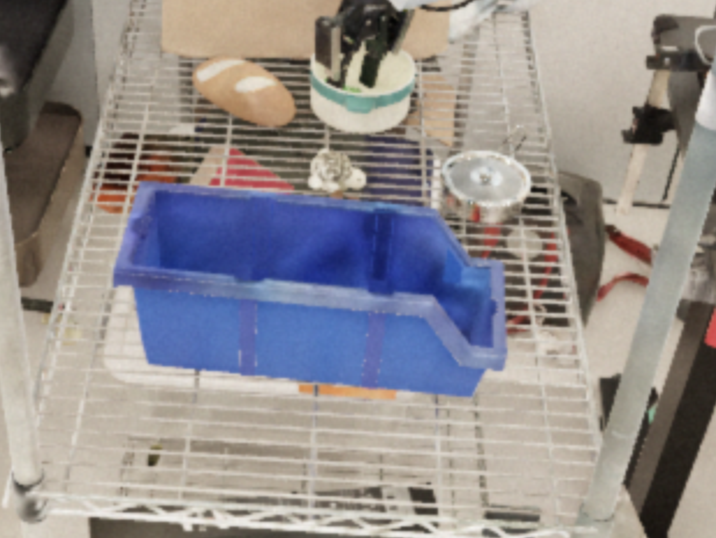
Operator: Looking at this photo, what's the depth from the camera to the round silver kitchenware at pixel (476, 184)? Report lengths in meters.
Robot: 1.51
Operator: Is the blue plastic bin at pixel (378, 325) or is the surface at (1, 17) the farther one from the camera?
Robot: surface at (1, 17)
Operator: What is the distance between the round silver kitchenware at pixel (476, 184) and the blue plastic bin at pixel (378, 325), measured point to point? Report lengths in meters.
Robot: 0.33
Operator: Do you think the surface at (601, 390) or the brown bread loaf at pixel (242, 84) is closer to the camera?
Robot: brown bread loaf at pixel (242, 84)
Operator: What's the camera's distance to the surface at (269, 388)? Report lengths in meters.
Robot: 1.87
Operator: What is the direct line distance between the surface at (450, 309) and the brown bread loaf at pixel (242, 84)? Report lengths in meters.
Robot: 0.42
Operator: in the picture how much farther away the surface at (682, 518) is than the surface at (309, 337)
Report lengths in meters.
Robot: 0.89
